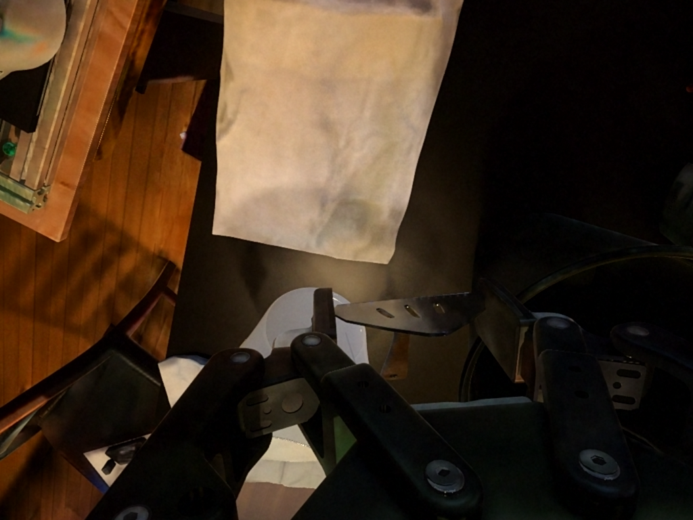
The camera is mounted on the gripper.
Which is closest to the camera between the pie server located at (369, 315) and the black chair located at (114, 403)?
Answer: The pie server.
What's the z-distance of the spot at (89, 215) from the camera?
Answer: 149.3 centimetres.
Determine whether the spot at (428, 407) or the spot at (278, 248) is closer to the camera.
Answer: The spot at (428, 407).
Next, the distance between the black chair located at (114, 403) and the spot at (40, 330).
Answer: 72.7 centimetres.
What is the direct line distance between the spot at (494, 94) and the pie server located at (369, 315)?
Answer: 49.5 centimetres.
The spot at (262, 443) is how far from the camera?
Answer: 11.8 centimetres.
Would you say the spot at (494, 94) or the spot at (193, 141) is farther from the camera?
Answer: The spot at (193, 141).
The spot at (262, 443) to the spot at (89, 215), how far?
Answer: 161.4 centimetres.
